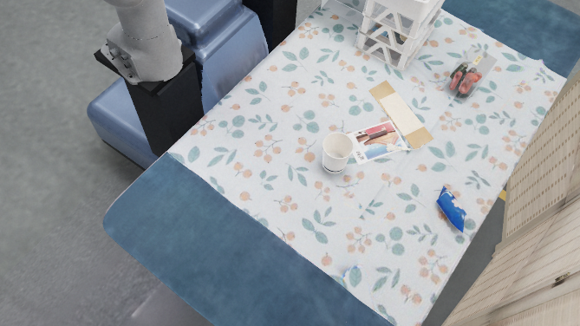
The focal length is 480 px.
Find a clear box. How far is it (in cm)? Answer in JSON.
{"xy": [473, 59], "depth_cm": 124.2}
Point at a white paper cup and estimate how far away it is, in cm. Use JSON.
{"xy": [341, 141], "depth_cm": 116.5}
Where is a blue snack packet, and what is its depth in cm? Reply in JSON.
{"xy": [449, 203], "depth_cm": 112.0}
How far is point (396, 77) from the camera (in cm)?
134.3
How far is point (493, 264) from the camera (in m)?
1.75
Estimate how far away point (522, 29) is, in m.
1.47
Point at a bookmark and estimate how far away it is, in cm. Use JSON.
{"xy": [402, 123], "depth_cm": 126.6}
